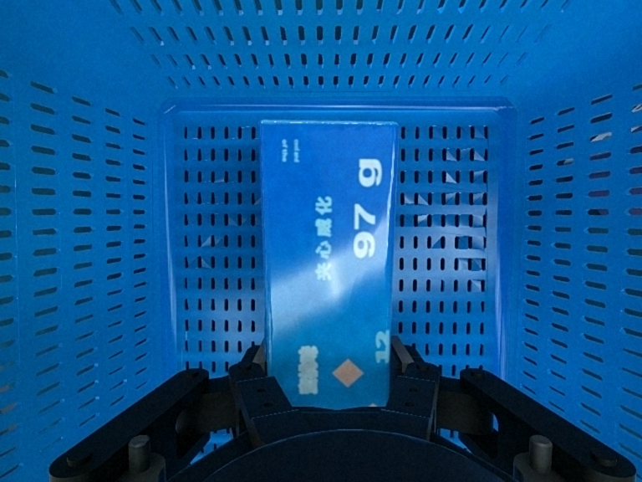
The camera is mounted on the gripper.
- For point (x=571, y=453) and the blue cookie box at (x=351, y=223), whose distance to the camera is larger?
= blue cookie box at (x=351, y=223)
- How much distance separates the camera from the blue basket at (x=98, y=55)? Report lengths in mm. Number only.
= 161
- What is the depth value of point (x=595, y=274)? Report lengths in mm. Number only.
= 158
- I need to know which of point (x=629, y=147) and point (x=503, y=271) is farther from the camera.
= point (x=503, y=271)
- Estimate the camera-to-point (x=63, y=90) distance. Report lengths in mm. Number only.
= 150
